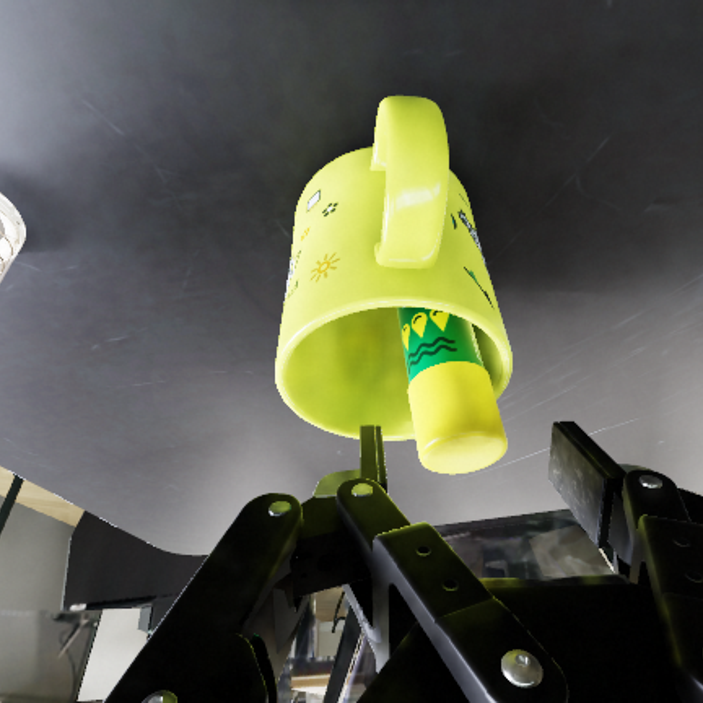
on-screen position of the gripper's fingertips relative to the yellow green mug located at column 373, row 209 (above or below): Below
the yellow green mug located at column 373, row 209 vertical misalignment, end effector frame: Up: 76 mm
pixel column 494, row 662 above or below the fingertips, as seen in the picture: Below
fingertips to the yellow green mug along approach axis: 37 mm
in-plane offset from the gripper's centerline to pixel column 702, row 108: Right: 106 mm, up: 115 mm
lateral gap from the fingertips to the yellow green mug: Left: 29 mm
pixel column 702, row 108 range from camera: 203 mm
